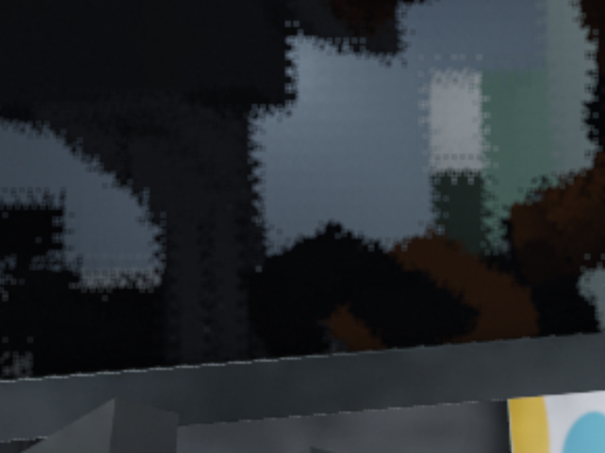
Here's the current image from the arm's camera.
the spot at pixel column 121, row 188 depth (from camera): 0.222 metres
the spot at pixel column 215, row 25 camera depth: 0.217 metres
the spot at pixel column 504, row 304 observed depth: 0.206 metres
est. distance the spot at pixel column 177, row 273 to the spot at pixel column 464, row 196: 0.095 metres
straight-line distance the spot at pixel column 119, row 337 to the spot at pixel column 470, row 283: 0.113 metres
